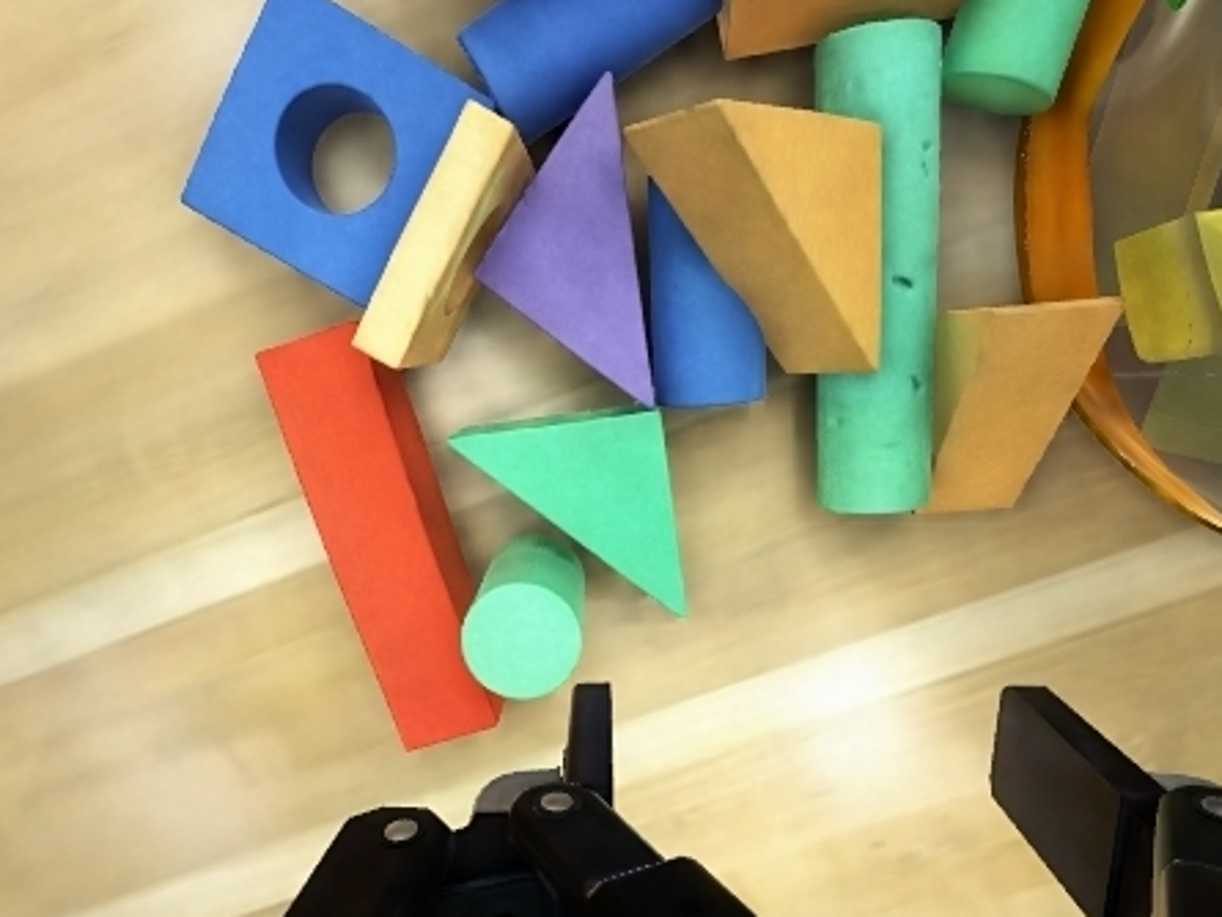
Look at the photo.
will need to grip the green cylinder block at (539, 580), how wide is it 3.6 cm
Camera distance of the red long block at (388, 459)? 31.4 cm
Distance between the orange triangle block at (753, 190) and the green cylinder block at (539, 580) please 13.0 cm
